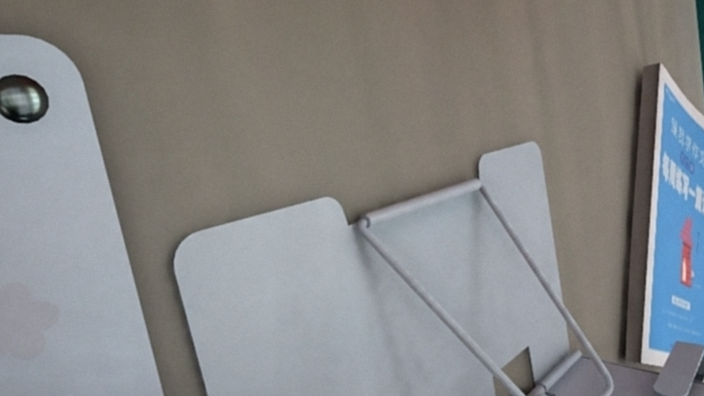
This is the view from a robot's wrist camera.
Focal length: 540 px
### I need to know: is the point at column 464, row 99 nearer the camera than the blue book at column 688, row 219 is?
Yep

### Camera distance of the point at column 519, row 269, in inches?
11 inches

### Let me check the distance from the point at column 674, row 158 to the blue book at column 688, row 219. (in inches)
2 inches

### What is the true 3D distance from the point at column 647, row 190 to the point at column 464, row 99, in inches?
8 inches

### What is the distance between the camera and the point at column 674, row 158, in inches?
16 inches

